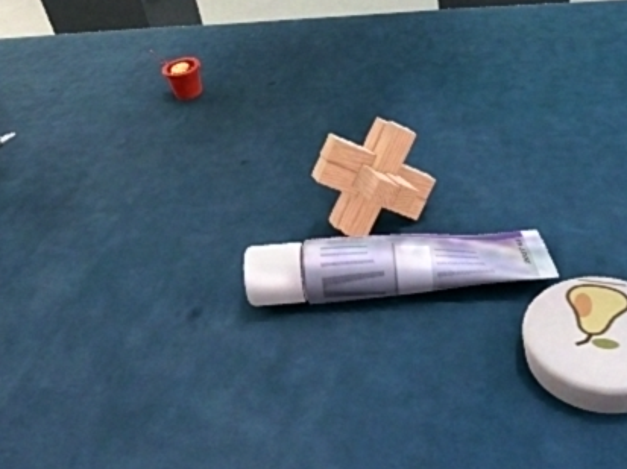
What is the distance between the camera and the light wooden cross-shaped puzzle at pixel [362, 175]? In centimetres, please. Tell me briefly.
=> Approximately 41.7cm.
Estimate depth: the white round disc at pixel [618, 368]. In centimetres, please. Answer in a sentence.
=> It's about 31.8cm away.
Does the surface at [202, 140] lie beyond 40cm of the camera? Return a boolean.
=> true
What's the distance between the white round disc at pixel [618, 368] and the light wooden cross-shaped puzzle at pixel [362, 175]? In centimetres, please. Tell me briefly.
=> Approximately 17.2cm.
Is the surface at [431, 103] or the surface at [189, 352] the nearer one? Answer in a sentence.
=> The surface at [189, 352] is closer.
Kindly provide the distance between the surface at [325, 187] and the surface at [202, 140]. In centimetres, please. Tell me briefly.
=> Roughly 12.9cm in a straight line.
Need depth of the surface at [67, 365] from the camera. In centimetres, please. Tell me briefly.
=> 40.7cm from the camera.
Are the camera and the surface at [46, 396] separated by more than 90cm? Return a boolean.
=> false
